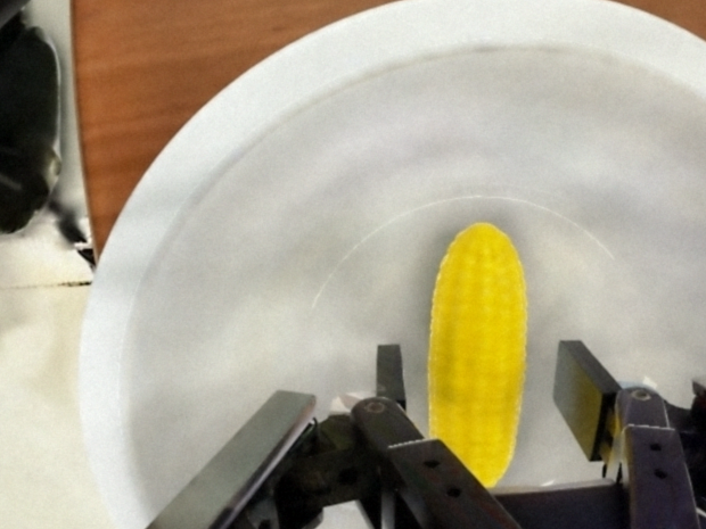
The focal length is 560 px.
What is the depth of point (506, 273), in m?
0.15
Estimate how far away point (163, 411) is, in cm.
13.4
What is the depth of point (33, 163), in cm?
78.6
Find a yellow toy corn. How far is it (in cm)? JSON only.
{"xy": [492, 401], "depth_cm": 15.8}
